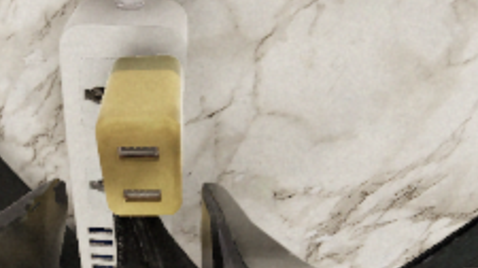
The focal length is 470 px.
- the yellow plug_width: 1 inch
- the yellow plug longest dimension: 2 inches
